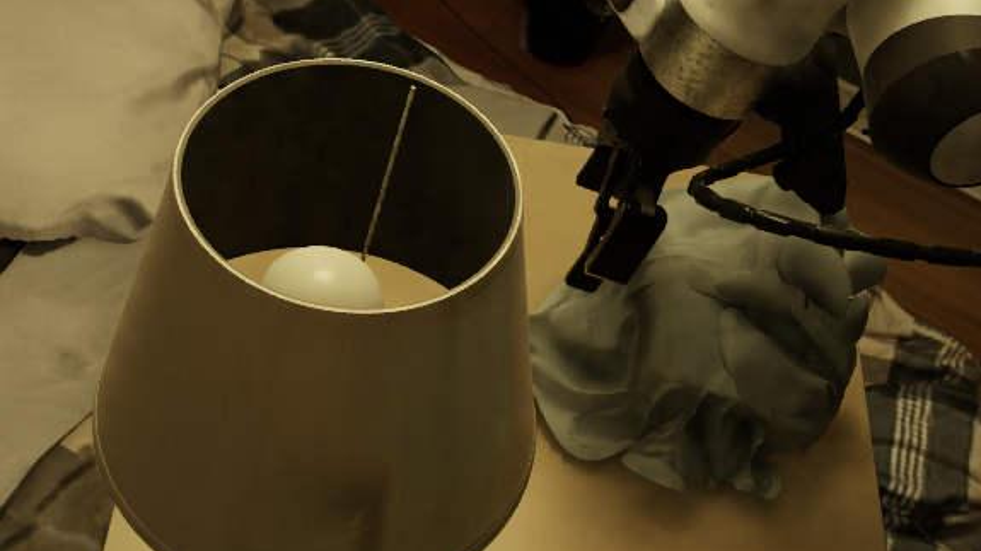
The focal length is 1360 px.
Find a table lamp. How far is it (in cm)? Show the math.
Location: (326, 495)
Edges: (119, 318), (533, 458)
Apparent span = sqrt((533 - 119)**2 + (458 - 318)**2) = 437 px
Physical span ~ 20.6 cm
Depth = focal length * physical span / apparent span = 1360 * 20.6 / 437 = 64.1 cm
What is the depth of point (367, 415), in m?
0.558
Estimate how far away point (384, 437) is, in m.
0.569
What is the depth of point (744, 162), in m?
0.745
